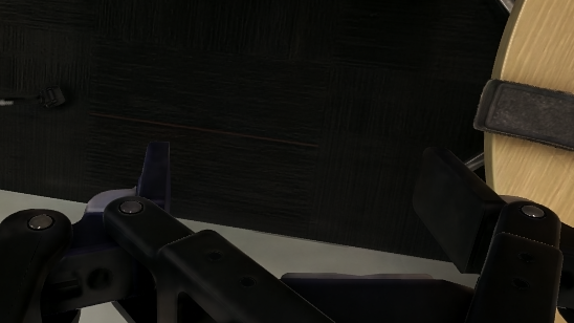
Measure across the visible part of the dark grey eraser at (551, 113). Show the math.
Actual span ≈ 5.8 cm
Opposite edges: (544, 144), (557, 90)
Span in pixels = √((557 - 544)² + (144 - 90)²) = 56 px
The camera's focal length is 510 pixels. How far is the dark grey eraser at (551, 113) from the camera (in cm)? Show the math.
Depth = focal length × actual span / span in pixels = 510 × 5.8 / 56 = 52.8 cm
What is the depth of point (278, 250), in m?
1.180
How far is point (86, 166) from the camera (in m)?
1.361
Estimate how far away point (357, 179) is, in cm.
124.7
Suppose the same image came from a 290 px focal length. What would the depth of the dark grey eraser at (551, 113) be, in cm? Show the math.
Depth = focal length × actual span / span in pixels = 290 × 5.8 / 56 = 30.0 cm
